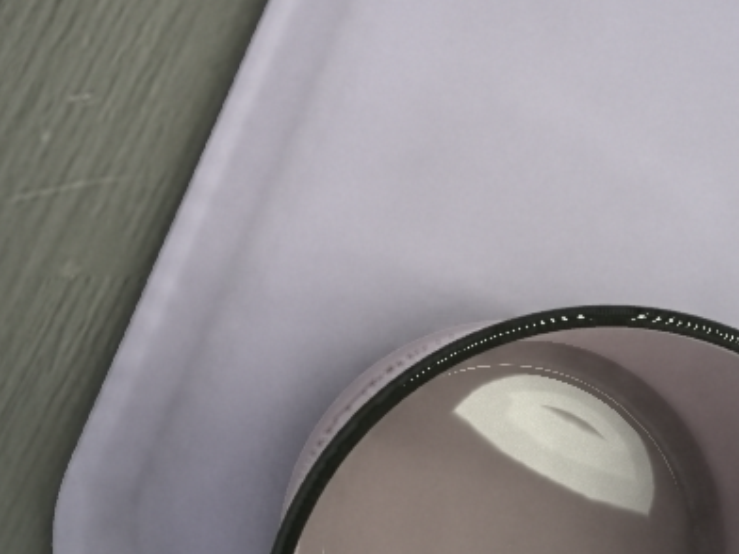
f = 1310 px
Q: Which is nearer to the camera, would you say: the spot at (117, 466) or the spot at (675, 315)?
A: the spot at (675, 315)
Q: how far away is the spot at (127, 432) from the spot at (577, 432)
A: 8.2 centimetres
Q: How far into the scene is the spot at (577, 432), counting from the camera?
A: 23.9 centimetres
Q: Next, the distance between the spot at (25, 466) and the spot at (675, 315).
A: 13.3 centimetres
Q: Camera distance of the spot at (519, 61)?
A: 24.7 centimetres
